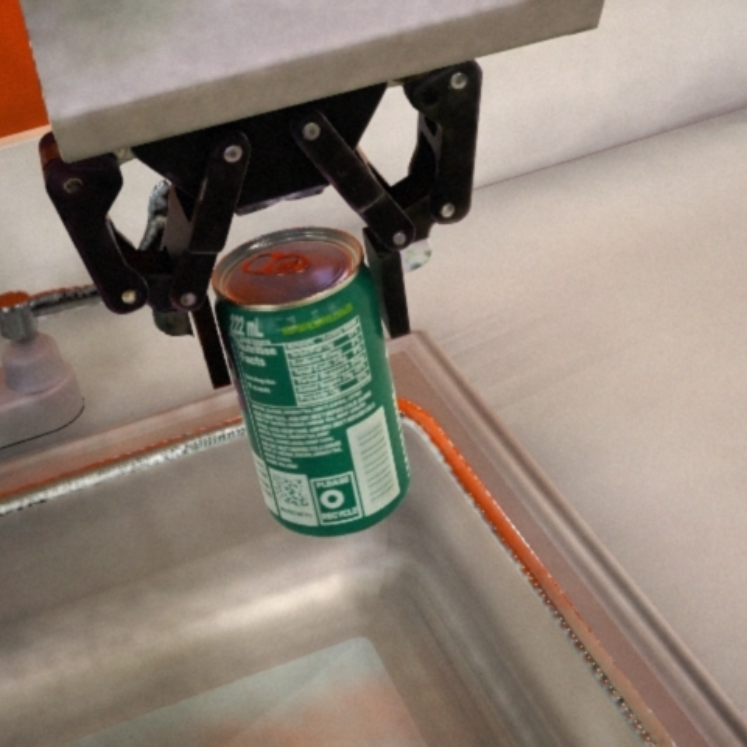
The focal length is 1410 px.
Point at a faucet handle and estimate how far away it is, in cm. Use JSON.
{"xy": [16, 308], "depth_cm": 66.5}
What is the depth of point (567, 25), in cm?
33.9
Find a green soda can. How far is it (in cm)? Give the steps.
Location: (327, 476)
Edge pixels: (277, 230), (353, 533)
Size in pixels = √((353 − 277)² + (533 − 230)²) = 312 px
Physical size ≈ 11.3 cm
Distance = focal length × physical size ÷ size in pixels = 1410 × 11.3 ÷ 312 = 51.1 cm
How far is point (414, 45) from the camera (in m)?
0.328
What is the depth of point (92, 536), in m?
0.676
